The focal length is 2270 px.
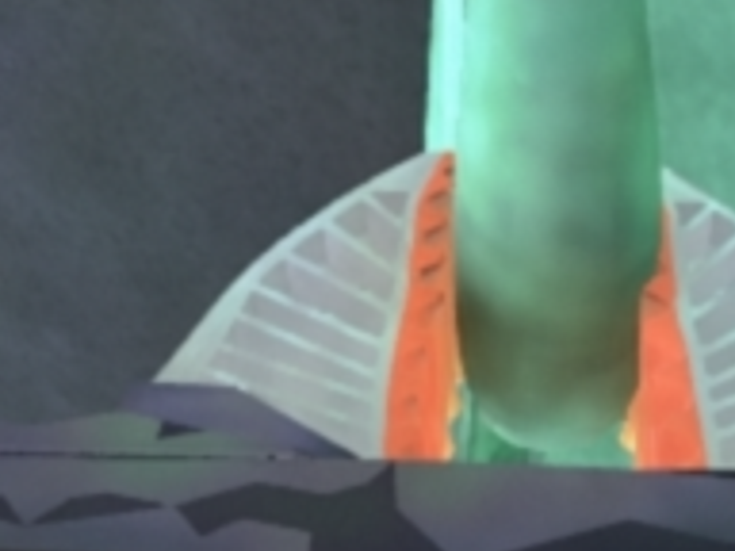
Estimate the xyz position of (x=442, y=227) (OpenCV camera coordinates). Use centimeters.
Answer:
(0.5, -0.3, 15.1)

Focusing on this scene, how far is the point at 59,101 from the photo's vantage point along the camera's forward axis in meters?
0.30

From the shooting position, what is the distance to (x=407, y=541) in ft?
0.24

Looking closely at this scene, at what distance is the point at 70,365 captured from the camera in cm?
34.1

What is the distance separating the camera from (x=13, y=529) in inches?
2.94

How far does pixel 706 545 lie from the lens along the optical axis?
2.93 inches

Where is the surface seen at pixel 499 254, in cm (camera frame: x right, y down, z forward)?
(0.8, -0.1, 14.2)

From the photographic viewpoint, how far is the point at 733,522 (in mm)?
75

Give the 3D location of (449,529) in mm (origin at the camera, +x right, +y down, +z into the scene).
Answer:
(3, 8, 74)

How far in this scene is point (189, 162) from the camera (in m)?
0.29

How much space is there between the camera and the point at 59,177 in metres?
0.31

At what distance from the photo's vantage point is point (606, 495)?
76 mm
